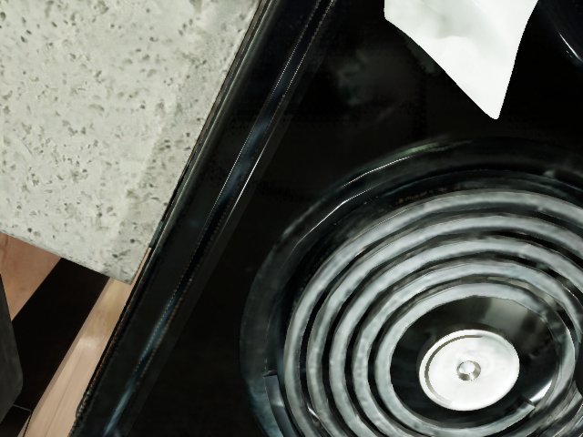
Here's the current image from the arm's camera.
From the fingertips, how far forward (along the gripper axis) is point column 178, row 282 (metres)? 0.152 m more.
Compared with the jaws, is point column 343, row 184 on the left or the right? Right for point column 343, row 184.
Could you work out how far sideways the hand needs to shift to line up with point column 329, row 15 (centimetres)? From here, 1.4 cm right.
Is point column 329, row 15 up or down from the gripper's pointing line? For pointing at point column 329, row 15, the required vertical shift in gripper coordinates is up.
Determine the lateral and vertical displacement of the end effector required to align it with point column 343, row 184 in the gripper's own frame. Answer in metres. Shift 0.022 m right and 0.033 m down.
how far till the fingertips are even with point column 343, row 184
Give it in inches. About 6.3 in.
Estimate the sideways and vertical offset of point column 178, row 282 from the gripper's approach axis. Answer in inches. The gripper should go 2.1 in left and 3.1 in down.
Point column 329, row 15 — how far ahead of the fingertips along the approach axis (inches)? Around 6.3 in to go.
